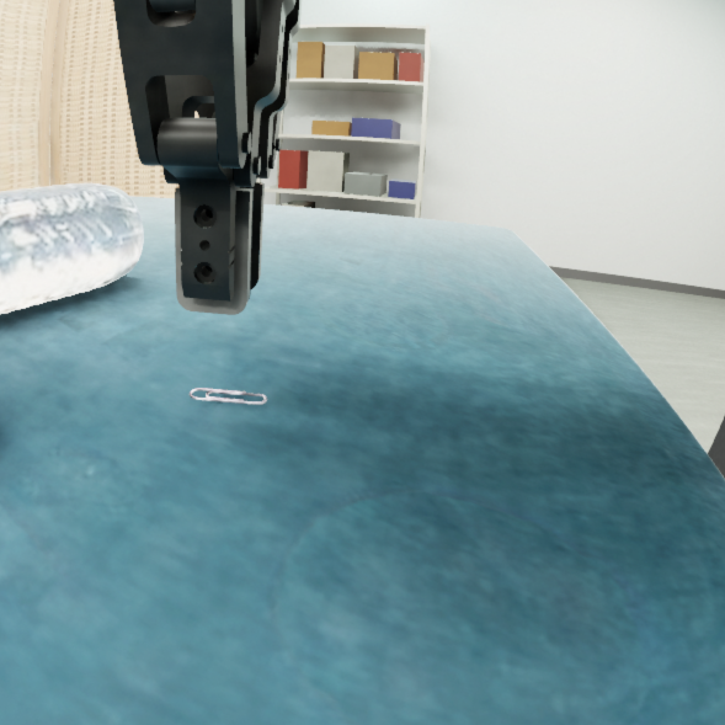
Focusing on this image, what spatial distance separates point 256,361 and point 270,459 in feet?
0.215

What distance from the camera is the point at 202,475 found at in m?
0.119

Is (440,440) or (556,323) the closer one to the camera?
(440,440)

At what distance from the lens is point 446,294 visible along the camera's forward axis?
29.3 centimetres

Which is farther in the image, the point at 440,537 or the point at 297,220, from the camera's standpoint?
the point at 297,220

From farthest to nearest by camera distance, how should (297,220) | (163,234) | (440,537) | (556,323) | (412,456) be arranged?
(297,220), (163,234), (556,323), (412,456), (440,537)

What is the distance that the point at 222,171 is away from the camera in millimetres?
92

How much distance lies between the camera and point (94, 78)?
2.281ft

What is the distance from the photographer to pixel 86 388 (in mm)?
146

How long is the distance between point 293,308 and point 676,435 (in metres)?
0.203

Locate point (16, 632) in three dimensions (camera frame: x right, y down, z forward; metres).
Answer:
(-0.066, 0.061, 0.061)

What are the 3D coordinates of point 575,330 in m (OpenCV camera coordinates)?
(0.129, -0.014, 0.248)

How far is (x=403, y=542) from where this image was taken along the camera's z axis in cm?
10.7

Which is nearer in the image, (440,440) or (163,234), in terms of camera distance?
(440,440)

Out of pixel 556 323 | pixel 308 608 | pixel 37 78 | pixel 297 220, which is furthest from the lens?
pixel 37 78

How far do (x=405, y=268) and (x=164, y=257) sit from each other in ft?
0.637

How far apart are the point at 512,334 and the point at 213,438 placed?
6.67 inches

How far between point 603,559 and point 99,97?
1079 mm

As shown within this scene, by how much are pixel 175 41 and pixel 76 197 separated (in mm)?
185

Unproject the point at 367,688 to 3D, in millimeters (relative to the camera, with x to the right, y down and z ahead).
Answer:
(3, 63, 70)

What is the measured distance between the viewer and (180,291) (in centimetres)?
12.4

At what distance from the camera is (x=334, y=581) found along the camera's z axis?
9.4 cm

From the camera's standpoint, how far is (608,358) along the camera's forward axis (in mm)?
213
